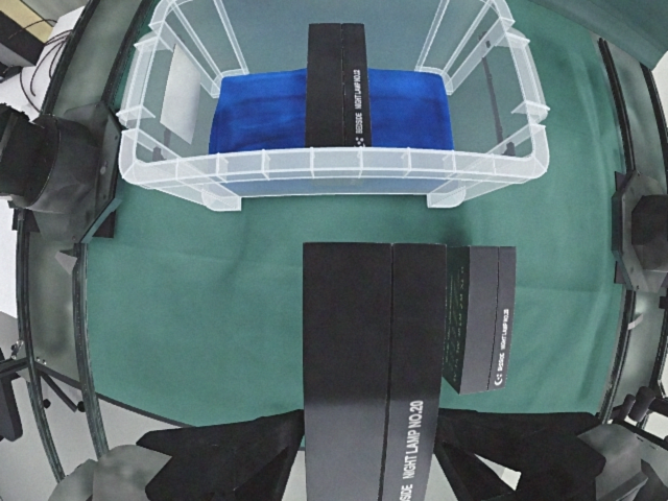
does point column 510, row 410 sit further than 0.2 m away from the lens yep
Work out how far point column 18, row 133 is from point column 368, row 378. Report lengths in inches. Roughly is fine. 16 in
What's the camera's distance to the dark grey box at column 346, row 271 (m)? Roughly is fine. 0.10 m
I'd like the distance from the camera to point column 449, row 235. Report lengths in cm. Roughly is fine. 34 cm
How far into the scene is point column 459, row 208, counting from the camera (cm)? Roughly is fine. 34 cm
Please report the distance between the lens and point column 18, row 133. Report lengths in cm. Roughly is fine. 19 cm
